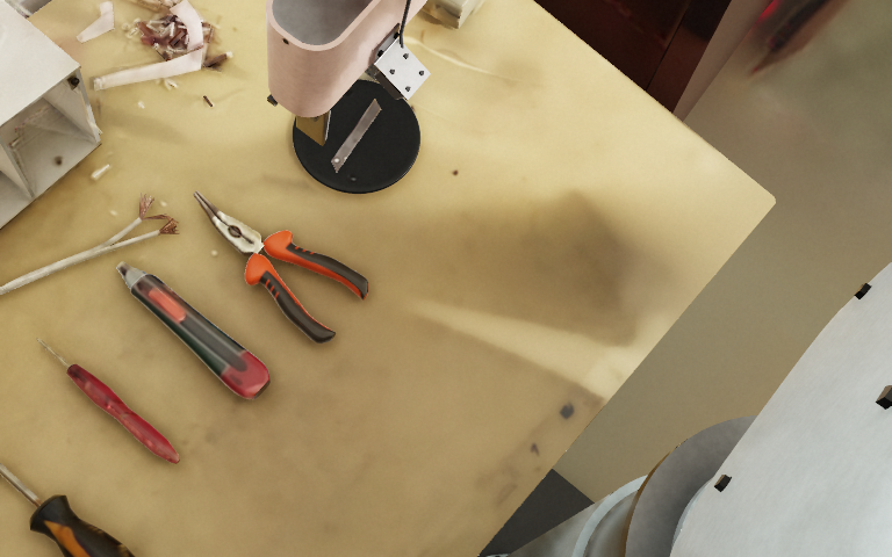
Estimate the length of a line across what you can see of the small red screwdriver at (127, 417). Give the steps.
Actual size ≈ 14.3 cm
Endpoints: (37, 337), (177, 462)
Size in the image = √((177 − 37)² + (462 − 337)²) = 188 px
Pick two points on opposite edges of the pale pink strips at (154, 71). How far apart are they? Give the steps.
Actual size ≈ 9.2 cm
Endpoints: (94, 88), (201, 58)
Size in the image = √((201 − 94)² + (88 − 58)²) = 111 px
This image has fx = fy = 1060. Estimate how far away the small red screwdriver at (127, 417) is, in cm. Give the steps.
Distance = focal length × actual size / size in the image = 1060 × 14.3 / 188 = 80.6 cm
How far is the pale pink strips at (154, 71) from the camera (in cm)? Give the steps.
Distance = focal length × actual size / size in the image = 1060 × 9.2 / 111 = 87.9 cm
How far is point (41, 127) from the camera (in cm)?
86.4
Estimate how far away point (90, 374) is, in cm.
79.0
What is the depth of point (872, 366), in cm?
32.8
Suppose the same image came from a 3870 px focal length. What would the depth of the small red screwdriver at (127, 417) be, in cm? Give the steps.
Distance = focal length × actual size / size in the image = 3870 × 14.3 / 188 = 294.4 cm
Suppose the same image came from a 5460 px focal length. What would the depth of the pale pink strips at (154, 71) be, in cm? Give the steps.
Distance = focal length × actual size / size in the image = 5460 × 9.2 / 111 = 452.5 cm
